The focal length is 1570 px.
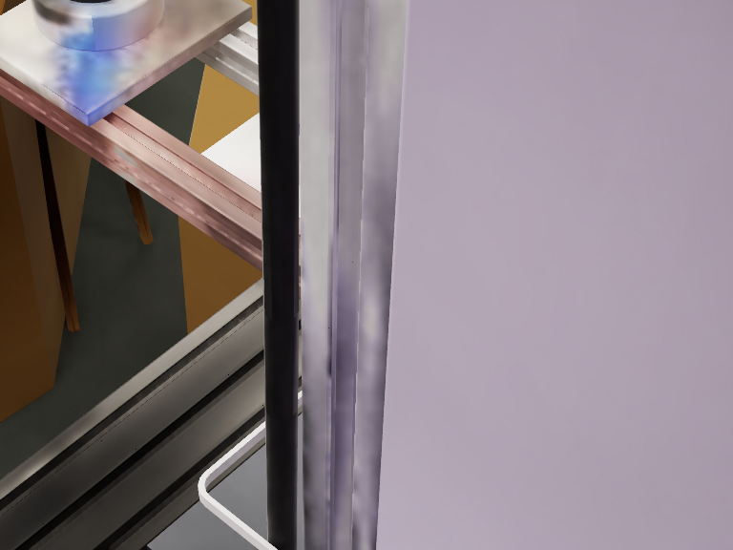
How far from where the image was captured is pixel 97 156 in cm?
101.8

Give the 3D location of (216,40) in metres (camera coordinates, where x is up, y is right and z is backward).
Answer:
(0.158, -0.101, -1.059)

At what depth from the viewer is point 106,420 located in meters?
0.890

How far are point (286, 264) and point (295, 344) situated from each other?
28mm

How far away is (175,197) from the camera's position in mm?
992

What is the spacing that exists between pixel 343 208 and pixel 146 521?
1.713 ft

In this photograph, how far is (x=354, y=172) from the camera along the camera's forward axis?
352 millimetres

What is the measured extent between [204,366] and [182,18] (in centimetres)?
27.2

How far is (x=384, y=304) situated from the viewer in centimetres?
35.8

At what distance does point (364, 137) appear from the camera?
0.328 meters

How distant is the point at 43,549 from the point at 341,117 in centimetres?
54.1

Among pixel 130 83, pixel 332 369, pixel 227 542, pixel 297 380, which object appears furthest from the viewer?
pixel 130 83

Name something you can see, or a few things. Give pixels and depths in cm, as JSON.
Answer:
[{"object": "long black rod", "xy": [279, 64], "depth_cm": 29.2}]

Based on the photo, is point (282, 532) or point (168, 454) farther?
point (168, 454)

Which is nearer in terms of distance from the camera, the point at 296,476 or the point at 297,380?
the point at 297,380

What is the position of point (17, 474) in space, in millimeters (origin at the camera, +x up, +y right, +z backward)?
(-108, -190, -855)

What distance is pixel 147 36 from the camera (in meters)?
1.046

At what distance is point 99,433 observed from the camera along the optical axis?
2.910 feet
